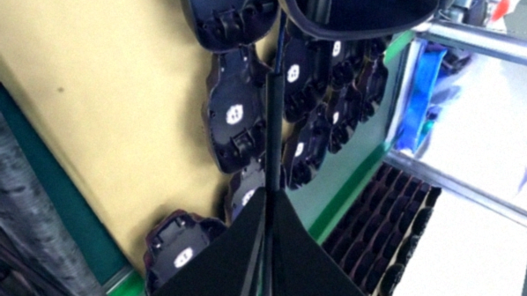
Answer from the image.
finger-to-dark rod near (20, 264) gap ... 18 centimetres
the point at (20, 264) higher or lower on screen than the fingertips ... lower
